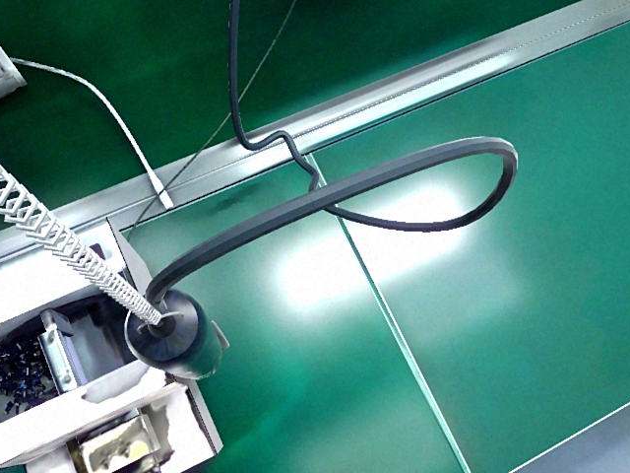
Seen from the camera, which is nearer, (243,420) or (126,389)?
(126,389)

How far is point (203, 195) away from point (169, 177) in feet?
0.127

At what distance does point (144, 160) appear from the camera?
1.913 feet

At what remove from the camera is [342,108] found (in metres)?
0.629

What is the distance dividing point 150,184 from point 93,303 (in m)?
0.171

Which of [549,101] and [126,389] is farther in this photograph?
[549,101]

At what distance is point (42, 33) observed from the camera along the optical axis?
0.627 m

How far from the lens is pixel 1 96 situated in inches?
23.27

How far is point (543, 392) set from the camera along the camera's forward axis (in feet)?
1.851

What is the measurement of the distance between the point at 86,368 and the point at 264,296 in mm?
180

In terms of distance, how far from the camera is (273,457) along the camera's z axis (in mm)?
526

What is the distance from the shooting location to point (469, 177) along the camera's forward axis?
2.035 ft

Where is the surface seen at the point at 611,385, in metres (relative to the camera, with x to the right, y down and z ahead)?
(0.293, 0.147, 0.572)

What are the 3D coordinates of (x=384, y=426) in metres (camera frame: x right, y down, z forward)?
(0.065, 0.177, 0.542)

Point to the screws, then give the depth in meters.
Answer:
(32, 341), 0.433 meters

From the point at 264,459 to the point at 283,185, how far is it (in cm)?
26.4

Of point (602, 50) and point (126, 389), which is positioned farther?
point (602, 50)

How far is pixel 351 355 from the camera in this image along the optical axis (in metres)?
0.558

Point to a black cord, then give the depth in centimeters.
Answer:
[260,225], 18.5 centimeters
